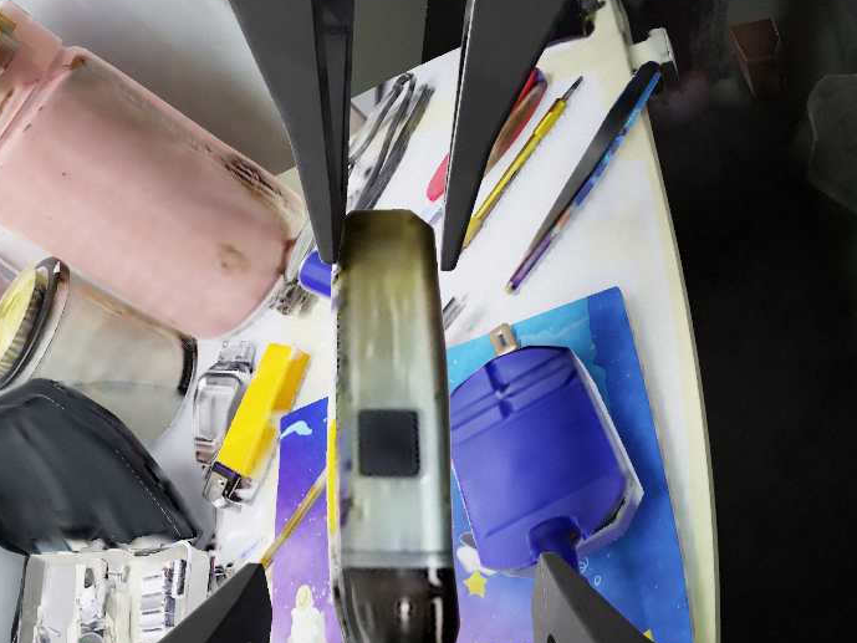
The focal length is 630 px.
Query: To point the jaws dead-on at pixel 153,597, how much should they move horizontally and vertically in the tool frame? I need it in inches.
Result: 4.5 in left; 4.7 in down
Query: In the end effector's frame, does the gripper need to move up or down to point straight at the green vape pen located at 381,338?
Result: up
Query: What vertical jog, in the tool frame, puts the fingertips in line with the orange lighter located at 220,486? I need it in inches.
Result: 3.2 in down
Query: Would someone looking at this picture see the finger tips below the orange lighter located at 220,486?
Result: yes
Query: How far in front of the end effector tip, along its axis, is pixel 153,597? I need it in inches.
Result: 3.9 in
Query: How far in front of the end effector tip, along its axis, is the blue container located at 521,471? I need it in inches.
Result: 2.6 in
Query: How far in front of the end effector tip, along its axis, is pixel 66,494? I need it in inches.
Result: 5.7 in
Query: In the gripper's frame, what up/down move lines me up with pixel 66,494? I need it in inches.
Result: 3.9 in down
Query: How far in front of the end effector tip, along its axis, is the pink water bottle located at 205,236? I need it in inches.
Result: 7.6 in
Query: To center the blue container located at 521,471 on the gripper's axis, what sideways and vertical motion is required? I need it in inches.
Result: 1.3 in right; 0.8 in down
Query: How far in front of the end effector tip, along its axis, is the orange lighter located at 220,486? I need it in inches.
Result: 5.3 in
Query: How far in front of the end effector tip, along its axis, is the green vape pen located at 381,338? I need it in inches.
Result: 1.8 in
